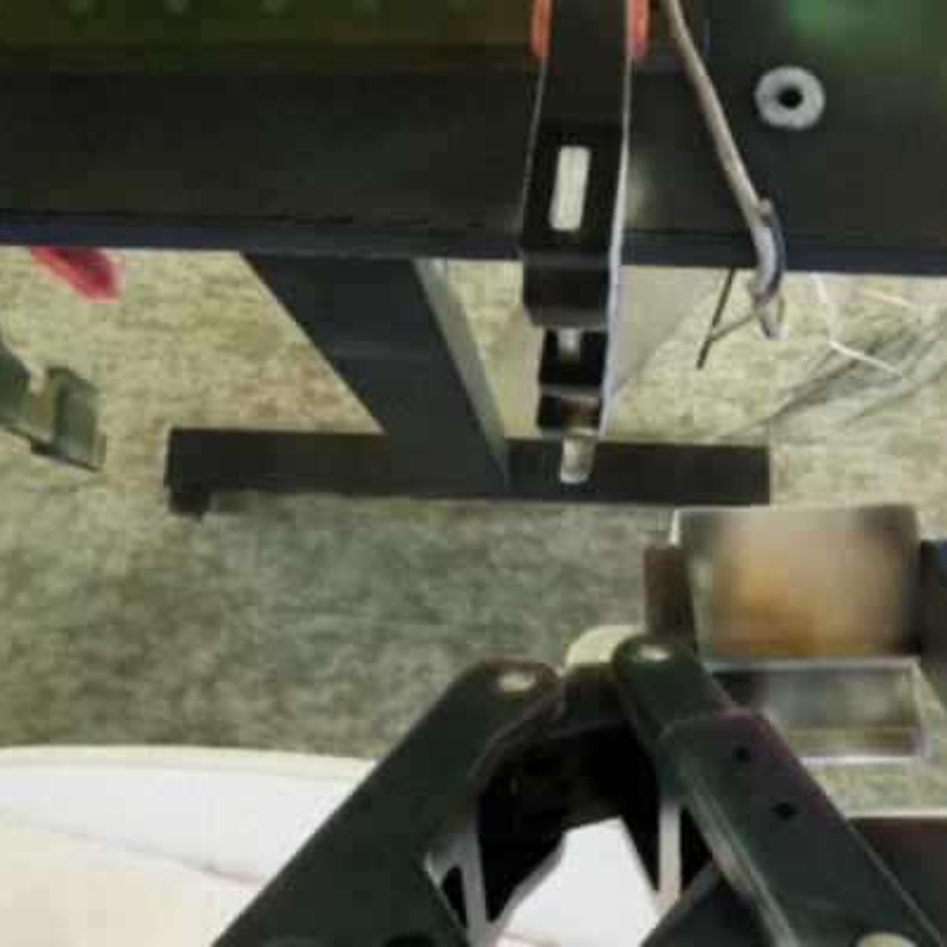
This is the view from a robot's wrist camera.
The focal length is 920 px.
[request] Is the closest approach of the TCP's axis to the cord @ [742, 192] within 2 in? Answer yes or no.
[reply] no
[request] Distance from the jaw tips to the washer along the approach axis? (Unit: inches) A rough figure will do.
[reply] 5
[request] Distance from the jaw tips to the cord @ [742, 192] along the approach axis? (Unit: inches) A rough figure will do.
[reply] 3
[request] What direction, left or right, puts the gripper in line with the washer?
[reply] right
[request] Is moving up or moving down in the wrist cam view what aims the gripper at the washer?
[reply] up
